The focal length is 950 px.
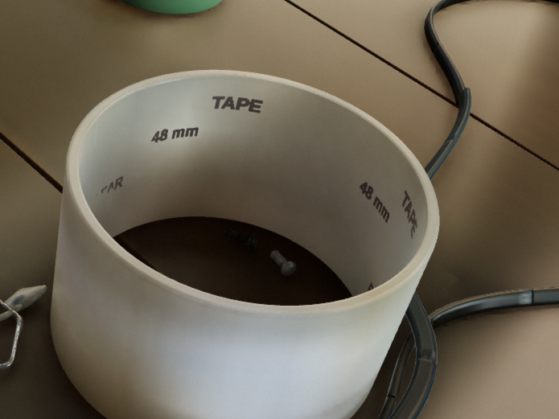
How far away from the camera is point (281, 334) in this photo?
189 millimetres

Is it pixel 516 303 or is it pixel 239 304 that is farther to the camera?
pixel 516 303

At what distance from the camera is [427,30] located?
383 millimetres

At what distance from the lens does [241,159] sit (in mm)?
265

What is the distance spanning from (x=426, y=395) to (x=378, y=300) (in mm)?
40

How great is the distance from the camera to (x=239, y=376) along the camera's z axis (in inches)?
7.75

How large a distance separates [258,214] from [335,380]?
79 millimetres

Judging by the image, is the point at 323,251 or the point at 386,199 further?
the point at 323,251

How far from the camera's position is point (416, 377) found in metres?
0.227

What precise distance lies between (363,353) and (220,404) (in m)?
0.033

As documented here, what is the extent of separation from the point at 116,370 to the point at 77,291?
0.019 m

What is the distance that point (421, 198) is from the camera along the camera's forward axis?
22.6 cm

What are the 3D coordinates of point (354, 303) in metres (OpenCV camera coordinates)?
(0.015, 0.019, 0.192)

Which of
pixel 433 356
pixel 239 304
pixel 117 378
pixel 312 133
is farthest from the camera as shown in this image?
pixel 312 133

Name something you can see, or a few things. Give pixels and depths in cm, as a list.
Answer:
- white tape roll (370,196): 24.9 cm

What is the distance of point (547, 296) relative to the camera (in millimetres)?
275

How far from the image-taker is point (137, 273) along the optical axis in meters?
0.187

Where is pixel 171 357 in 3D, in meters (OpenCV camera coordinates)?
(-0.022, 0.031, 0.196)
